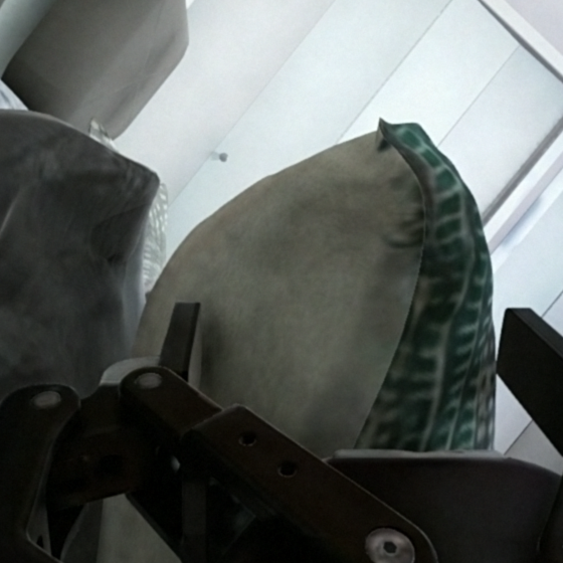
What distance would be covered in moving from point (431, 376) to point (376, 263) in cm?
2.7

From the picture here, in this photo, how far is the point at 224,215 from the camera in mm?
180

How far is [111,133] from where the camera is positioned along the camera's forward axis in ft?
3.983

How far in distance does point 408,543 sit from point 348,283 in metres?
0.064

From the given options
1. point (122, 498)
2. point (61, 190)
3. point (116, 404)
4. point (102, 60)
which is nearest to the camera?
point (116, 404)

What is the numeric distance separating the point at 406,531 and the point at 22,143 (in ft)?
0.850

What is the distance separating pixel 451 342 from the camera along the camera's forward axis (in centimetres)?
12.4

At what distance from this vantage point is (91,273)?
0.384 meters

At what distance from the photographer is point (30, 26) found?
0.852 metres

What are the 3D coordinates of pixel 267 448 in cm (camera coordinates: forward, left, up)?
(8.9, 0.2, -2.5)

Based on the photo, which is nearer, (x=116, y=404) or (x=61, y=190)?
(x=116, y=404)

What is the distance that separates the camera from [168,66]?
48.45 inches

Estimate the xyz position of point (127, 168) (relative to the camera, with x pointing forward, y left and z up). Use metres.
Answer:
(0.310, 0.088, 0.065)

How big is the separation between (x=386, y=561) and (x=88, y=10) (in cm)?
84.6

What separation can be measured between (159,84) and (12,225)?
111.8 cm

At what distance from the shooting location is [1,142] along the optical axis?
26.3 centimetres

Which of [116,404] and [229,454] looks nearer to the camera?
[229,454]

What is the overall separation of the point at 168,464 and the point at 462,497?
0.056 metres

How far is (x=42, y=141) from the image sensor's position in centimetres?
27.2

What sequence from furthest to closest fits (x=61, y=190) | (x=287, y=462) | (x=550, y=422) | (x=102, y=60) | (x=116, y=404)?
1. (x=102, y=60)
2. (x=61, y=190)
3. (x=550, y=422)
4. (x=116, y=404)
5. (x=287, y=462)

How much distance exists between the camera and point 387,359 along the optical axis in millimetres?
125

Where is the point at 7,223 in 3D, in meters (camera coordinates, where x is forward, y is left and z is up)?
(0.269, 0.135, 0.029)

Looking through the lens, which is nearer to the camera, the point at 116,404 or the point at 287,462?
the point at 287,462
